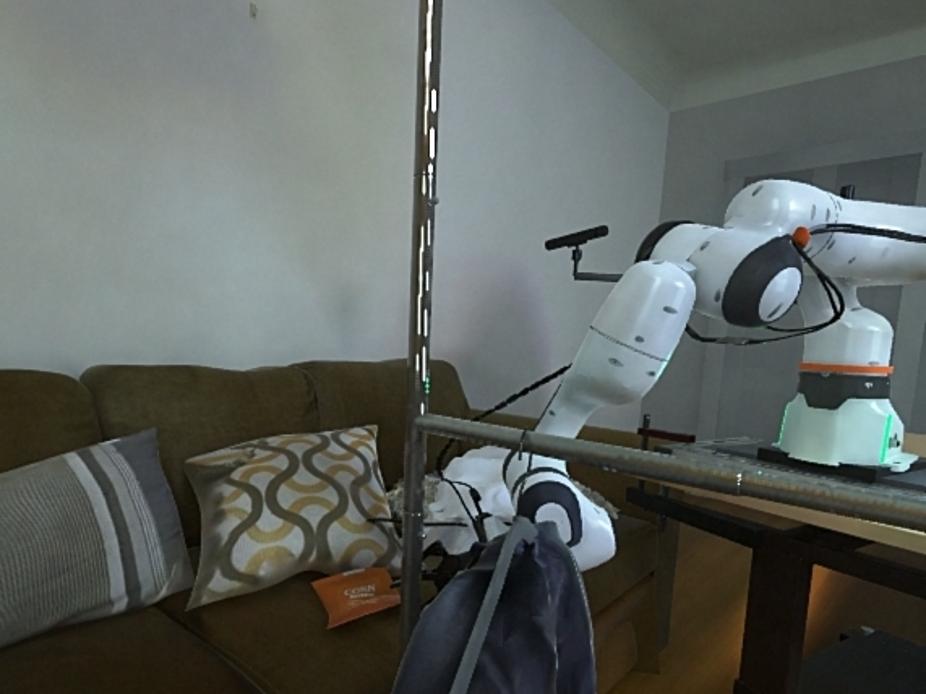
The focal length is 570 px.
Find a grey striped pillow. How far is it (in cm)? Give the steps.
Location: (13, 547)
Edge pixels: (1, 473), (43, 632)
Size in the image = sqrt((43 - 1)**2 + (632 - 473)**2) = 164 px
Actual size ~ 26.5 cm
Depth = focal length * actual size / size in the image = 570 * 26.5 / 164 = 92.1 cm
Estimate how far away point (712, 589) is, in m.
2.303
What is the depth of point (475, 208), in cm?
245.8
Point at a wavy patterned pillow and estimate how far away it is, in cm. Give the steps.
Location: (313, 508)
Edge pixels: (201, 528), (387, 497)
Size in the image = sqrt((387 - 201)**2 + (528 - 497)**2) = 189 px
Actual size ~ 37.3 cm
Depth = focal length * actual size / size in the image = 570 * 37.3 / 189 = 112.5 cm
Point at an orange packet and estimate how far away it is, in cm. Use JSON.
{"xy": [364, 589], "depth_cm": 99.0}
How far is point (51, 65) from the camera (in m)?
1.298
